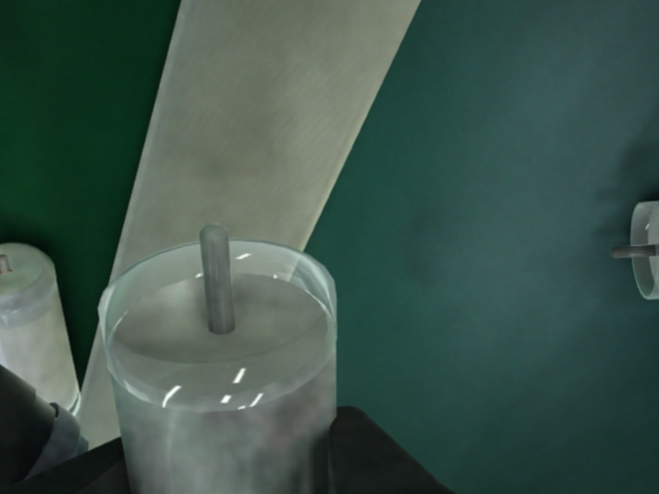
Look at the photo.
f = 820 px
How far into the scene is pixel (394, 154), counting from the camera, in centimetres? 17.0
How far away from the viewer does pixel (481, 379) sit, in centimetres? 22.0
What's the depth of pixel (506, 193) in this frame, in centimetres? 17.6
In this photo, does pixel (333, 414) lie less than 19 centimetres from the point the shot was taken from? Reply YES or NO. YES.
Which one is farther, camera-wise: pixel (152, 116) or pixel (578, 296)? pixel (578, 296)
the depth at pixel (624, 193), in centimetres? 17.4
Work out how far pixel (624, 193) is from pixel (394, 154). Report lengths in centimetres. 5.1
